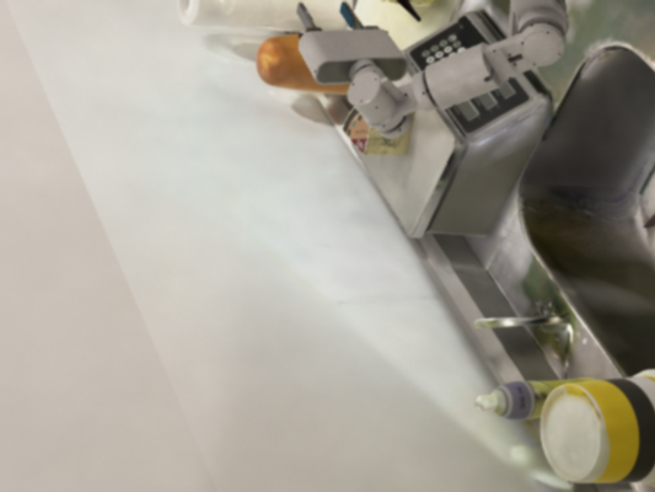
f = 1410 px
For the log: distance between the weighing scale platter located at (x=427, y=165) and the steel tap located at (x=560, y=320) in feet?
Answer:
About 1.4 ft.
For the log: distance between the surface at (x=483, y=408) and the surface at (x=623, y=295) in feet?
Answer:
About 1.3 ft.
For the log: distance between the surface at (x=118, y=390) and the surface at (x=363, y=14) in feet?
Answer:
About 3.8 ft.
